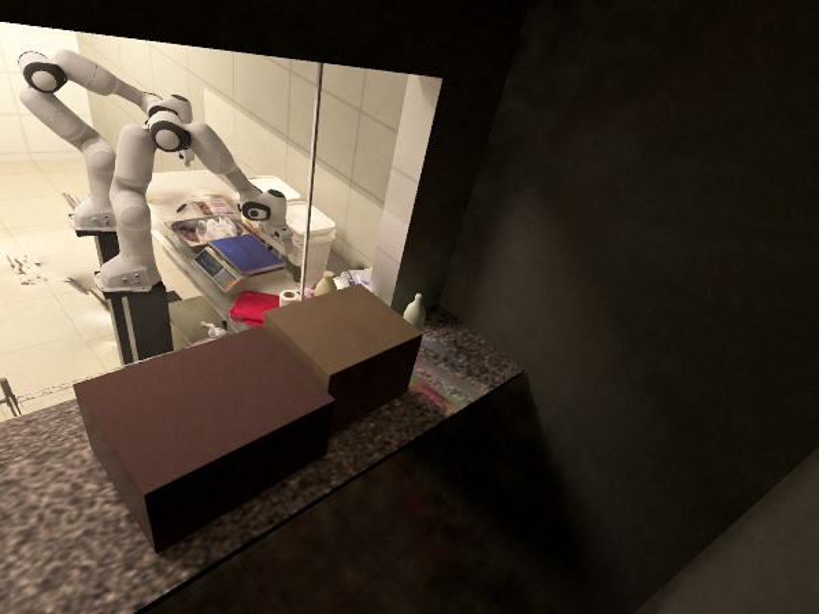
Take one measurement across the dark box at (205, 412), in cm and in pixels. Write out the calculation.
Actual span ≈ 42.9 cm
Edge pixels: (171, 353), (255, 496)
Apparent span = √((255 - 171)² + (496 - 353)²) = 166 px
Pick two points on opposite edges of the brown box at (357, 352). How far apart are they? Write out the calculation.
Actual span ≈ 42.5 cm
Edge pixels: (320, 294), (388, 402)
Apparent span = √((388 - 320)² + (402 - 294)²) = 128 px
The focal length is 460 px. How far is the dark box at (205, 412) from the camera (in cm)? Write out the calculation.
Depth = focal length × actual span / apparent span = 460 × 42.9 / 166 = 118.9 cm
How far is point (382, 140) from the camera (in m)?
2.076
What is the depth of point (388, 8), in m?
1.154
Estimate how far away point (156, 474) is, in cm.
96.2
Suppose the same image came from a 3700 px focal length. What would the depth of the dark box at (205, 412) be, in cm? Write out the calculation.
Depth = focal length × actual span / apparent span = 3700 × 42.9 / 166 = 956.2 cm
